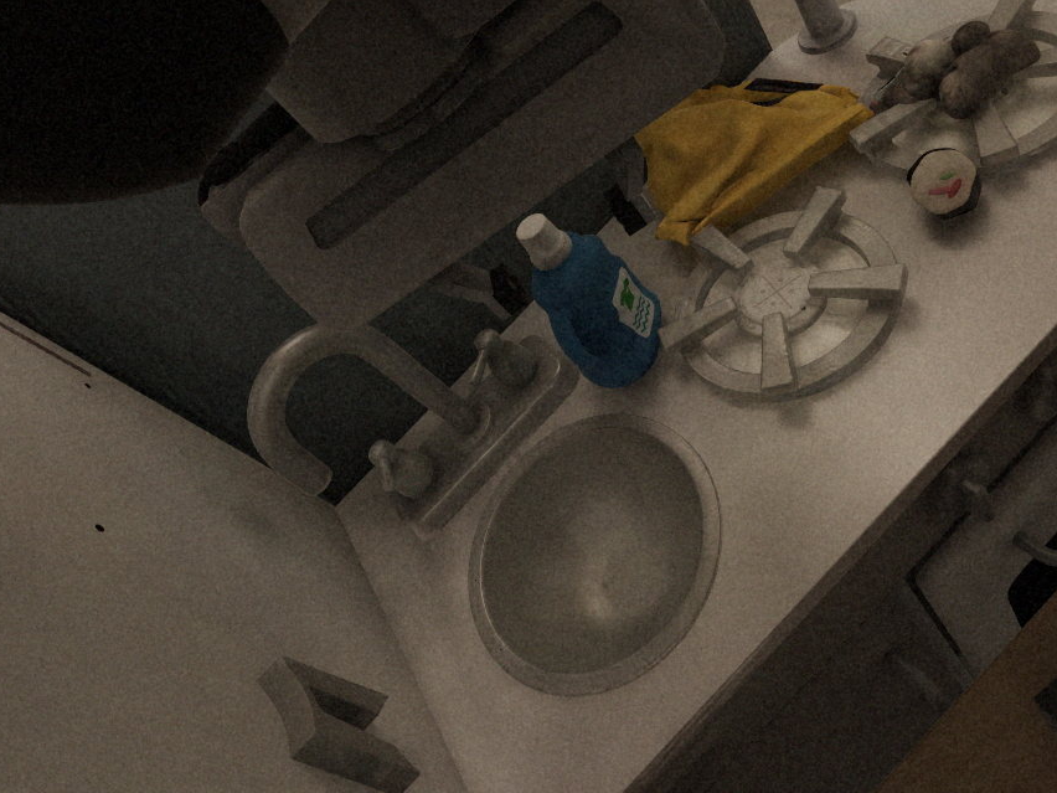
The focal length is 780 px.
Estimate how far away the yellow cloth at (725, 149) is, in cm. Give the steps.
True span: about 13.5 cm
Opposite edges: (654, 200), (820, 83)
Span in pixels = sqrt((820 - 654)^2 + (200 - 83)^2) = 203 px
Depth = focal length * true span / span in pixels = 780 * 13.5 / 203 = 51.9 cm
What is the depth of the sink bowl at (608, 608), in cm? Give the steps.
True span: about 15.9 cm
Opposite edges: (492, 658), (697, 453)
Span in pixels = sqrt((697 - 492)^2 + (658 - 453)^2) = 290 px
Depth = focal length * true span / span in pixels = 780 * 15.9 / 290 = 42.8 cm
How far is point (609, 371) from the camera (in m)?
0.456
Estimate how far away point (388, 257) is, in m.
0.318
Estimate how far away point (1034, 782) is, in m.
0.203
